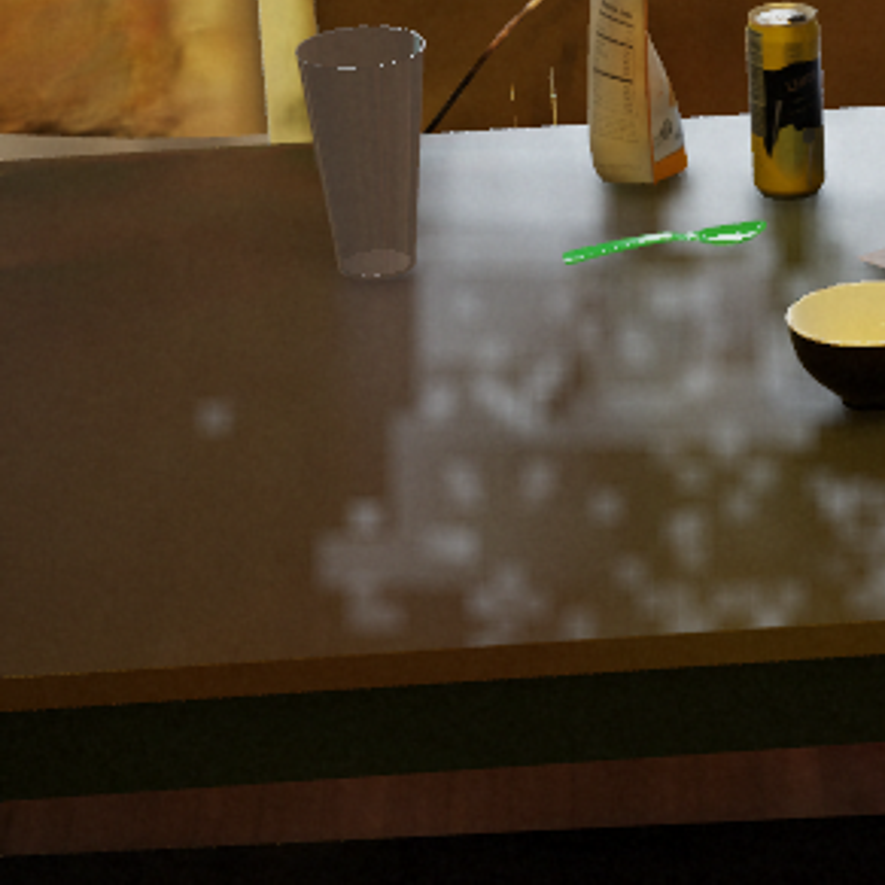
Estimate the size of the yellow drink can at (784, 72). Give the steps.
Physical size ~ 15.2 cm
Endpoints: (781, 3), (790, 200)
Apparent size = sqrt((790 - 781)**2 + (200 - 3)**2) = 197 px
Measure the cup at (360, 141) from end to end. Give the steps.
Physical size ~ 18.9 cm
Endpoints: (360, 27), (360, 279)
Apparent size = 279 - 27 = 252 px
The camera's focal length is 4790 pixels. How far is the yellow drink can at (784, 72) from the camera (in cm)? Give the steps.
Distance = focal length * physical size / apparent size = 4790 * 15.2 / 197 = 369.6 cm
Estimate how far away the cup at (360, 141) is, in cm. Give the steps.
Distance = focal length * physical size / apparent size = 4790 * 18.9 / 252 = 359.2 cm
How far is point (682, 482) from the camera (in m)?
3.214
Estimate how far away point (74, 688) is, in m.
2.975
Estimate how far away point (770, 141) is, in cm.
368.3
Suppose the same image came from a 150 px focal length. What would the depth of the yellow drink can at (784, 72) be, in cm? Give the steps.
Distance = focal length * physical size / apparent size = 150 * 15.2 / 197 = 11.6 cm
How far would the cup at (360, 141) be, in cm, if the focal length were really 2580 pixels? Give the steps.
Distance = focal length * physical size / apparent size = 2580 * 18.9 / 252 = 193.5 cm
